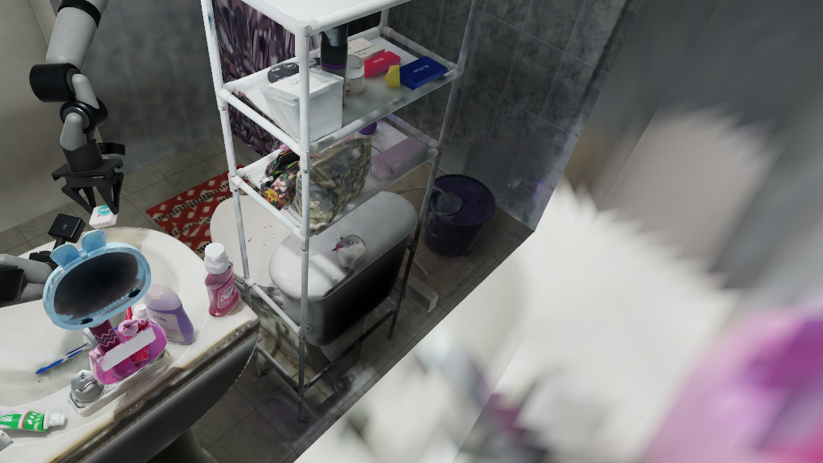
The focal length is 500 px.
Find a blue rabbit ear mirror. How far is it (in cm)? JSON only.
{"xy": [126, 272], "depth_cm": 70.9}
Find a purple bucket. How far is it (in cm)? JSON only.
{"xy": [454, 235], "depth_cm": 219.6}
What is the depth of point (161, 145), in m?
2.457
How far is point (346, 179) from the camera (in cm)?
105.0
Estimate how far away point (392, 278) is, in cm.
157.6
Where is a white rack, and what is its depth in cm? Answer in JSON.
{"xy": [312, 21], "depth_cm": 71.2}
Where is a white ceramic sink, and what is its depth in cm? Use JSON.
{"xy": [152, 442], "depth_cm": 99.0}
